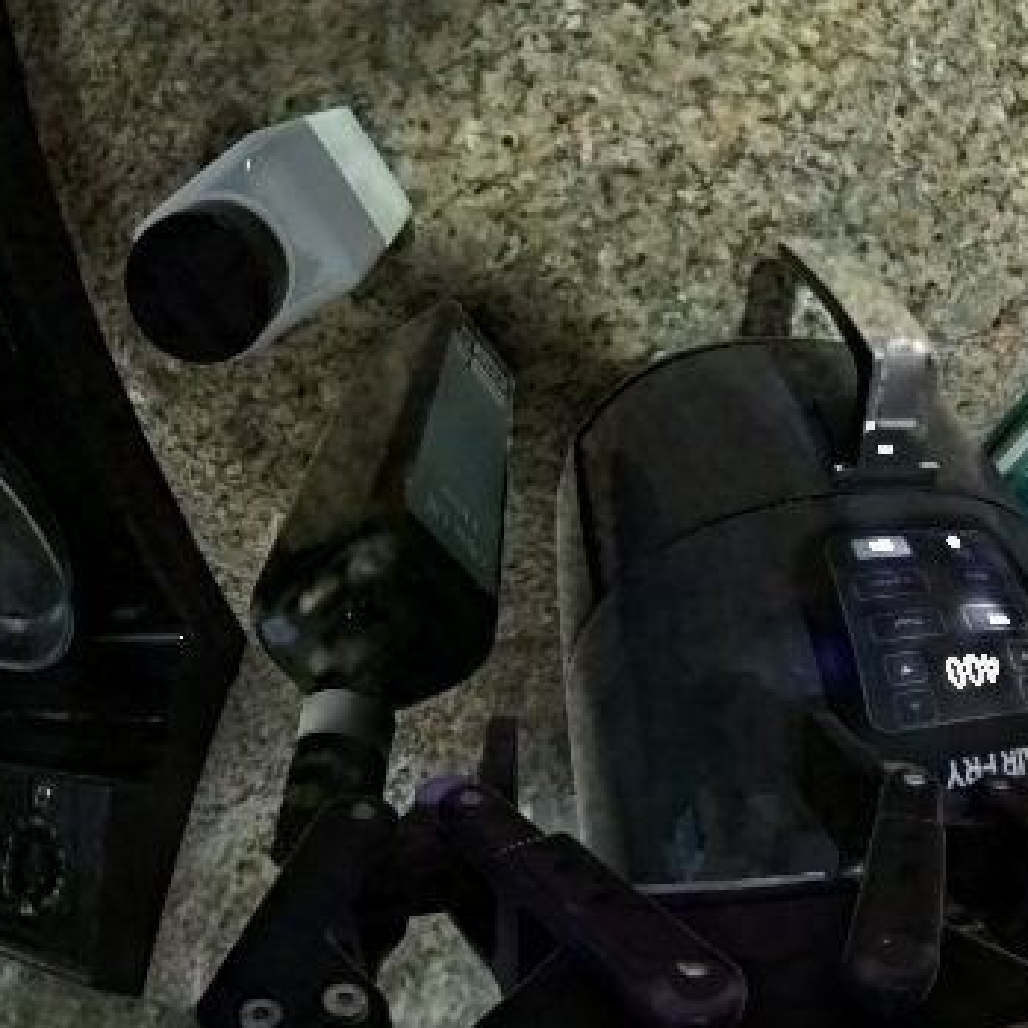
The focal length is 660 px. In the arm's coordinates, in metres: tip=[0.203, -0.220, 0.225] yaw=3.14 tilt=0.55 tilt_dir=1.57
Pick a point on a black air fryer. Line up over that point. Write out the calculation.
Black air fryer: pixel (773, 434)
Spot straight below the gripper: (595, 312)
Error right in the image ~ 0.072 m
Error up in the image ~ -0.005 m
Image right, in the arm's axes = (cos(yaw), sin(yaw)) = (cos(3.14), sin(3.14)) = (-1.000, 0.002)
Image up, in the arm's axes = (-sin(yaw), cos(yaw)) = (-0.002, -1.000)
Move = error right * image right + error up * image up = 0.072 * (-1.000, 0.002) + (-0.005) * (-0.002, -1.000) = (-0.072, 0.005) m
Target = tip + move = (0.203, -0.220) + (-0.072, 0.005) = (0.131, -0.215) m
Length of the move = sqrt((-0.072)**2 + 0.005**2) = 0.072 m
Lined up before the move (within 0.02 m)? 0.072 >= 0.02, so no
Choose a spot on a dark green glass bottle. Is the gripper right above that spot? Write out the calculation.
Dark green glass bottle: pixel (402, 628)
Spot straight below the gripper: (595, 312)
Error right in the image ~ -0.075 m
Error up in the image ~ -0.014 m
Image right, in the arm's axes = (cos(yaw), sin(yaw)) = (cos(3.14), sin(3.14)) = (-1.000, 0.002)
Image up, in the arm's axes = (-sin(yaw), cos(yaw)) = (-0.002, -1.000)
Move = error right * image right + error up * image up = -0.075 * (-1.000, 0.002) + (-0.014) * (-0.002, -1.000) = (0.075, 0.014) m
Target = tip + move = (0.203, -0.220) + (0.075, 0.014) = (0.278, -0.206) m
Length of the move = sqrt(0.075**2 + 0.014**2) = 0.076 m
Lined up (within 0.02 m)? 0.076 >= 0.02, so no
